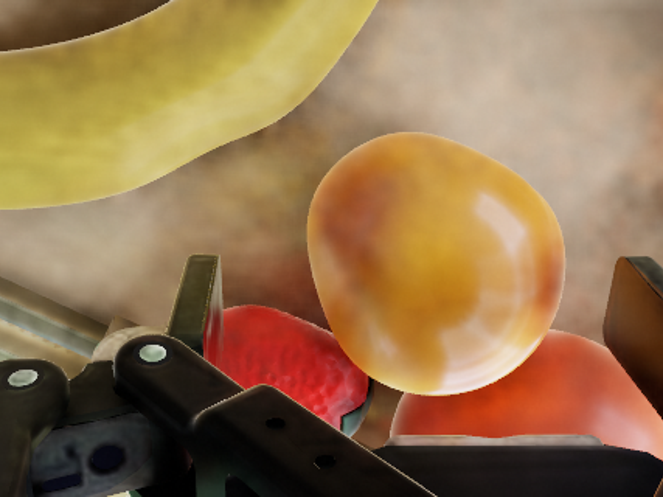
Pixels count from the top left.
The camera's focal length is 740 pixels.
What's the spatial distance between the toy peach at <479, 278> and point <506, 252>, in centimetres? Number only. 0.8
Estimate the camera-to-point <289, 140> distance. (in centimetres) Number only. 19.5
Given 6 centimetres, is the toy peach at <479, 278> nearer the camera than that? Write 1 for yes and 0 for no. 0
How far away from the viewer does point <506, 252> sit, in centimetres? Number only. 14.8
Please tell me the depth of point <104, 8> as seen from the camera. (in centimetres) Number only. 18.0
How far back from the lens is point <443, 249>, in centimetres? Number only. 14.6
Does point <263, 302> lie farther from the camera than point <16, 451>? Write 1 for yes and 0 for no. 1
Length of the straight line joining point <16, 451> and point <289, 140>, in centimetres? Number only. 11.9
